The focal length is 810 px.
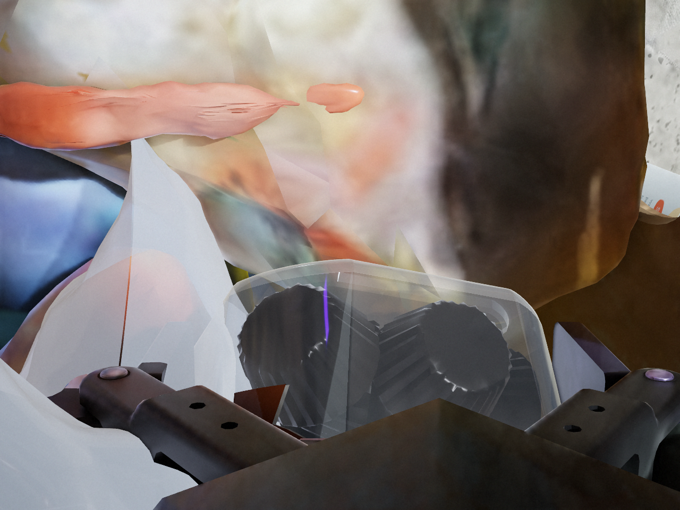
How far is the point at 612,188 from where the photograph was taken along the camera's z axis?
212mm

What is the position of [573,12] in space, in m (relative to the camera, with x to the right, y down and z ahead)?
(0.053, -0.055, 0.182)

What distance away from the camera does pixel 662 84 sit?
0.485 meters

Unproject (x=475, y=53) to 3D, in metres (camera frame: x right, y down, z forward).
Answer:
(0.030, -0.044, 0.175)

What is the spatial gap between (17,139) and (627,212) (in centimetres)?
15.8

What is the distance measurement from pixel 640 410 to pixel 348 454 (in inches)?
2.85

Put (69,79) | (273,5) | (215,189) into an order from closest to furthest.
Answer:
(273,5), (69,79), (215,189)

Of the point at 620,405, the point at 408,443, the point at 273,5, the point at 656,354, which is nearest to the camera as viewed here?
the point at 408,443

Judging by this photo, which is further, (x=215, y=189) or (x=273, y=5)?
(x=215, y=189)

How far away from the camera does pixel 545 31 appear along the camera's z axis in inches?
7.16

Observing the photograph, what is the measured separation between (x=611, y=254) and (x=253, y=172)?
101 millimetres

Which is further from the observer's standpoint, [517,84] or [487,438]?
[517,84]

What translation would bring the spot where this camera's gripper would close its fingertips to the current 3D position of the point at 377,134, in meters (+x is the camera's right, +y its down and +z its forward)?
(0.000, -0.050, -0.023)

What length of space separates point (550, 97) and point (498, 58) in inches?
0.72

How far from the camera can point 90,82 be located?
188 mm

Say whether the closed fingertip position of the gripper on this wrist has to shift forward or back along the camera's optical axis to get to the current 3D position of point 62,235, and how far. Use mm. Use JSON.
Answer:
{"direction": "forward", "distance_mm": 34}

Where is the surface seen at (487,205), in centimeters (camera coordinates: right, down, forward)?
(3.5, -1.2, 19.2)

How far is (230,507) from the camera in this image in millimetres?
62

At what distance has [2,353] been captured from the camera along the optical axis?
0.189m

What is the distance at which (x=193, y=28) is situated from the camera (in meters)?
0.175

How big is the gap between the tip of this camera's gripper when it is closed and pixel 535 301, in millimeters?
51

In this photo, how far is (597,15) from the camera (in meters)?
0.184

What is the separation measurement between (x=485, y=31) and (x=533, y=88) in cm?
2.1

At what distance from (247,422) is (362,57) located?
0.089 meters

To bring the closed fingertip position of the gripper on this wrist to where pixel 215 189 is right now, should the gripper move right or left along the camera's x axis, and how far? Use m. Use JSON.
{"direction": "left", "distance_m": 0.041}

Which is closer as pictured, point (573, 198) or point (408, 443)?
point (408, 443)

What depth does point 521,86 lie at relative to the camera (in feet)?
0.607
